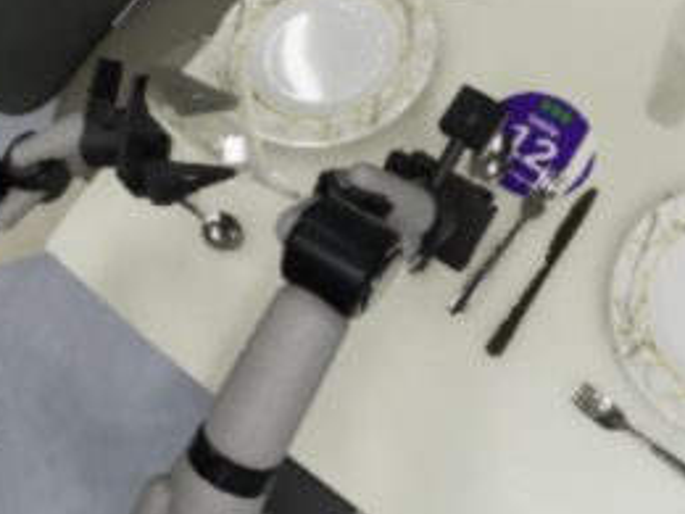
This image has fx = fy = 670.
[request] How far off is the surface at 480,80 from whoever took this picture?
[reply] 698 mm
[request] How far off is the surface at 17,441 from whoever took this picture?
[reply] 1444 mm
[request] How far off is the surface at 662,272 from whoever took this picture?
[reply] 604 mm
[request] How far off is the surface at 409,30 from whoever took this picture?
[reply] 708 mm
